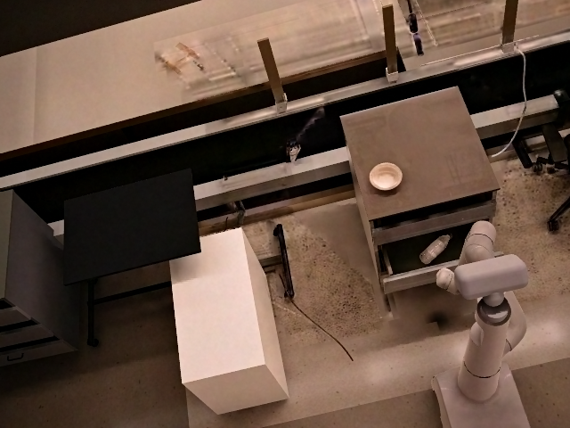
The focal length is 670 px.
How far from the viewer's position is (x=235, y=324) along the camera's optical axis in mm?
3218

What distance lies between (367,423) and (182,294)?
116.3cm

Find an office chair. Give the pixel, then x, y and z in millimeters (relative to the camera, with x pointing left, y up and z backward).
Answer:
[554,143], at (-1319, 347, -3283)

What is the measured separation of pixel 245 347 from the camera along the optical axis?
10.334ft

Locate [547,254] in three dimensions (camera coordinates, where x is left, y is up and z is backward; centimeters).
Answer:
(-145.7, -22.5, -372.5)

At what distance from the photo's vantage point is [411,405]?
136.27 inches

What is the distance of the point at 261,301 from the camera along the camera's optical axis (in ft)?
11.484

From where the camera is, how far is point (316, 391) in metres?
3.588

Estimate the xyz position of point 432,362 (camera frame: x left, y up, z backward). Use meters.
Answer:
(-0.780, -0.785, -3.549)

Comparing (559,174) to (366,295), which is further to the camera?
(366,295)

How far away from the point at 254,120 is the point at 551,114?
5.463 feet

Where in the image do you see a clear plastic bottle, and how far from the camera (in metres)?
(430, 255), 3.350 metres

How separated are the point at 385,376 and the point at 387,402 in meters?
0.136

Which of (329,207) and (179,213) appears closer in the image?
(179,213)

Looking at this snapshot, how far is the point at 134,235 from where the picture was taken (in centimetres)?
335.0

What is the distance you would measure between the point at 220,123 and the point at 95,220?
2.711ft

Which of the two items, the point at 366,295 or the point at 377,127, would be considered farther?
the point at 366,295

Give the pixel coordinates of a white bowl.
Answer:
(384,174)

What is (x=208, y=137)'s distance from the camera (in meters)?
3.615

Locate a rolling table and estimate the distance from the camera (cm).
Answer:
(158, 212), 339.2 cm

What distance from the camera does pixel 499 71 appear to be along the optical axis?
356.8 cm
